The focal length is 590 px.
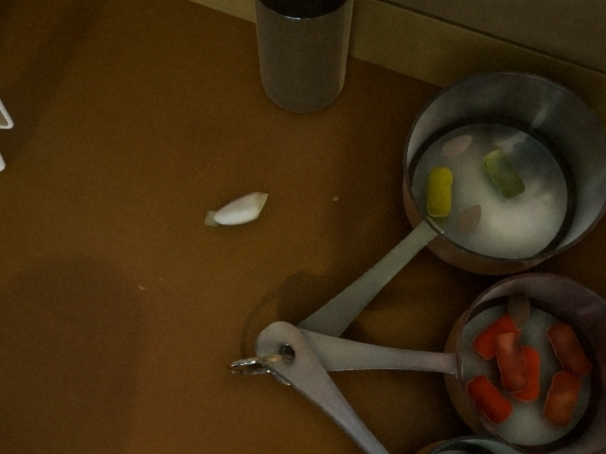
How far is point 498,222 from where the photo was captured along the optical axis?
0.28 meters

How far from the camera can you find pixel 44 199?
287 mm

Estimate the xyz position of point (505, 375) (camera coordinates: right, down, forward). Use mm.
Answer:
(83, 61, 247)

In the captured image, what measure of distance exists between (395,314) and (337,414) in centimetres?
6.0

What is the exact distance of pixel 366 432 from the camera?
0.22 meters

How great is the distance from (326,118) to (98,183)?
0.12 meters

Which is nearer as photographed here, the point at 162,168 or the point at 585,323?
the point at 585,323

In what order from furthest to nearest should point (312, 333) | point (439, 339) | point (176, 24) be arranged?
point (176, 24) > point (439, 339) > point (312, 333)

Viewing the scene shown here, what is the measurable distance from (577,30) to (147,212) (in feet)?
0.68

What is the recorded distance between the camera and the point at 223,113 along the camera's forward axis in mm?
303

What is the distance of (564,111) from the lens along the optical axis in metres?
0.26

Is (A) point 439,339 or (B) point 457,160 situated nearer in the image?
(A) point 439,339

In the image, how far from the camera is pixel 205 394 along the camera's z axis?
25.6cm

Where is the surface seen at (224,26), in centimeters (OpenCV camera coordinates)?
(-4.2, -10.9, 32.1)

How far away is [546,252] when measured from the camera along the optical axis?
0.27 metres

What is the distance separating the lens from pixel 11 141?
297 millimetres

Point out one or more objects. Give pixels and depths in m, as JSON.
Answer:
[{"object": "spice jar", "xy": [311, 49], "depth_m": 0.253}, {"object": "small white garlic clove", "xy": [239, 210], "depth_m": 0.280}, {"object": "red jelly sweet", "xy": [495, 405], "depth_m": 0.246}]

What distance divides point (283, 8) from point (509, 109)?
0.12 metres
